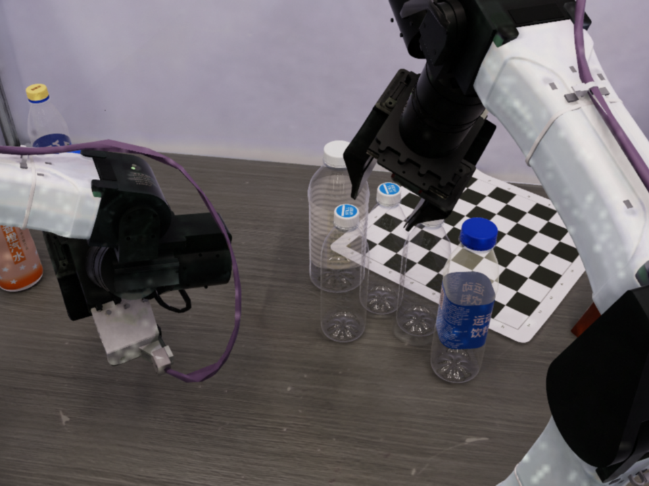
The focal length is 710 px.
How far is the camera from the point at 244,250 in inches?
43.56

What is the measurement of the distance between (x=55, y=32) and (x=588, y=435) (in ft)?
3.737

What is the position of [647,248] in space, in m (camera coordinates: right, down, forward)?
(0.161, 0.003, 0.357)

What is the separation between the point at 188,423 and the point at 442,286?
1.142 ft

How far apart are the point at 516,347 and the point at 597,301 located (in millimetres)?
586

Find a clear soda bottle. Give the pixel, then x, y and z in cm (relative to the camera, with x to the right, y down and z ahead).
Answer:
(51, 122), at (-40.6, -18.0, 104.6)

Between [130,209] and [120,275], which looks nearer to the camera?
[130,209]

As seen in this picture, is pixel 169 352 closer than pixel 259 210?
Yes

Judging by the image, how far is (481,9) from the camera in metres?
0.434

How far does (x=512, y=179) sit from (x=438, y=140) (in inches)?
30.10

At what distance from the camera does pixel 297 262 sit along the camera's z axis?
108.4 cm

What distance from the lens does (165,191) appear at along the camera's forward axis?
1226 millimetres

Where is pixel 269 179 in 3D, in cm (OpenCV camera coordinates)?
(-9.8, -11.2, 125.4)

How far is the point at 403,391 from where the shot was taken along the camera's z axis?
897 millimetres

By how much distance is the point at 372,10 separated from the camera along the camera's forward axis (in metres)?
1.131

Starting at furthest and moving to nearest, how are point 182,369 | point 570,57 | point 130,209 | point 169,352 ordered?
point 182,369, point 169,352, point 130,209, point 570,57

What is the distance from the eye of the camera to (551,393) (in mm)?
425

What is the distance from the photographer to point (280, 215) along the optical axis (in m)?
1.175
